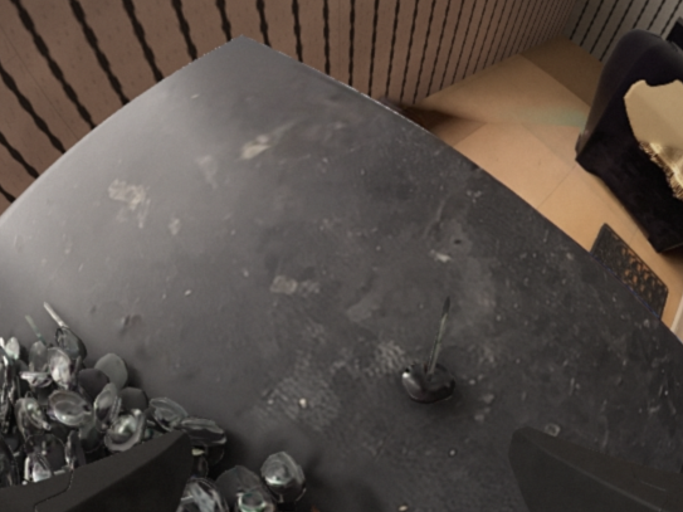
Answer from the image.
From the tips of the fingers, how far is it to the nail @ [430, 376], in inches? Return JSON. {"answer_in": 3.8}
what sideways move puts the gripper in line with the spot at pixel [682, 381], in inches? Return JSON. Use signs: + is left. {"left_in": -10.2}
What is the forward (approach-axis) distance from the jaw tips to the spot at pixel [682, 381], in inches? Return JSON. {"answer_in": 3.1}
